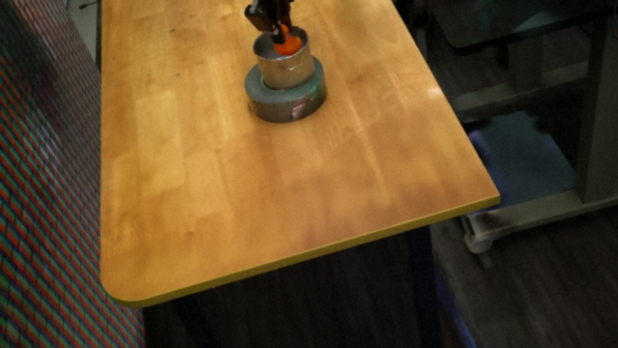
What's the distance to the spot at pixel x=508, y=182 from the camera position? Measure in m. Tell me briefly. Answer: Close to 1.87 m.
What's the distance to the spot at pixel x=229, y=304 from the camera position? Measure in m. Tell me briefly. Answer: Close to 1.89 m.
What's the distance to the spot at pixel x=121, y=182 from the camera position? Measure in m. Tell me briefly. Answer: Close to 1.20 m.
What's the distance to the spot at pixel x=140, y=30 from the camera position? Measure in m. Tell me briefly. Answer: Close to 1.51 m.
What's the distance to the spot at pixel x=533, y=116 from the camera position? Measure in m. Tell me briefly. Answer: Close to 2.02 m.
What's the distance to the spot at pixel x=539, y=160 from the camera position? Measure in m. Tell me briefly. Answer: Close to 1.90 m.
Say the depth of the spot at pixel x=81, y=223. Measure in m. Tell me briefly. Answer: Looks like 1.69 m.
